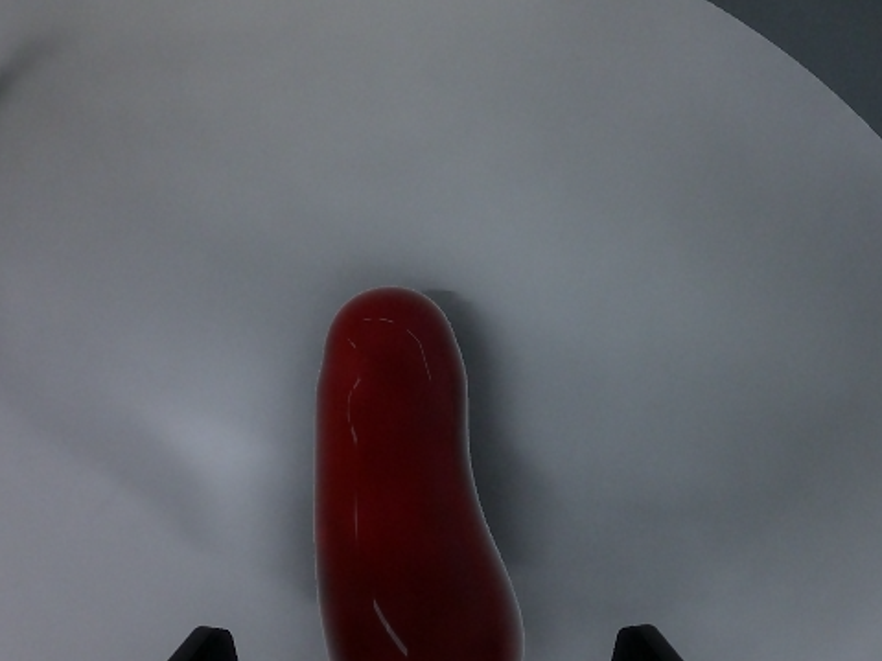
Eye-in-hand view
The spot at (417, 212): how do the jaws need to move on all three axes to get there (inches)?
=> left 0.1 / up 3.7 / forward 1.0
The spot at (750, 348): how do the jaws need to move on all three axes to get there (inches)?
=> right 3.5 / up 2.4 / forward 1.0
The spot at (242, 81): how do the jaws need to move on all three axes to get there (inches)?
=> left 2.0 / up 5.4 / forward 1.0
